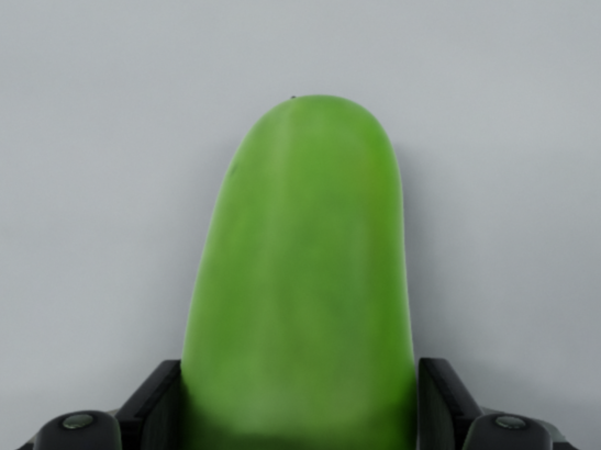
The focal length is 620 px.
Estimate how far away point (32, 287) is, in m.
0.178
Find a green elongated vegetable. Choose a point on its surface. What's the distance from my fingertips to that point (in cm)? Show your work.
Where the fingertips would meet: pixel (306, 400), depth ≈ 14.1 cm
Green elongated vegetable: pixel (281, 353), depth ≈ 11.7 cm
Forward = object depth - fingertip depth = 11.7 - 14.1 = -2.4 cm
Right of the fingertips ≈ -0.4 cm
Down from the fingertips ≈ -1.8 cm
Distance = sqrt(forward^2 + right^2 + down^2) = sqrt((-2.4)^2 + (-0.4)^2 + (-1.8)^2) = 3.0 cm
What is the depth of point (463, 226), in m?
0.188
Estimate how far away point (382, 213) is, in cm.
14.2
